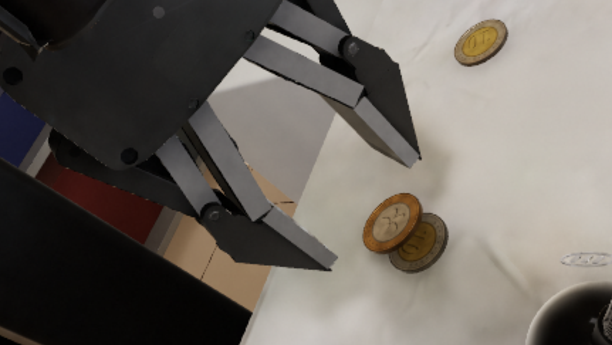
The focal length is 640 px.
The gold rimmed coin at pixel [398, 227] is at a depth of 262 mm.
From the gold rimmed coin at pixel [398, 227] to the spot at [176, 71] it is 123 mm.
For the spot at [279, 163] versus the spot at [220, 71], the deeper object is the spot at [279, 163].
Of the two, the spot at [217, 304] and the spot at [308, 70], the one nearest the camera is the spot at [308, 70].
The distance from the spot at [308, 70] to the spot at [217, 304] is 672 mm.
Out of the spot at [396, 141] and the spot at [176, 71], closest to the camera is the spot at [176, 71].
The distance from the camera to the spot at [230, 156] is 204 mm.
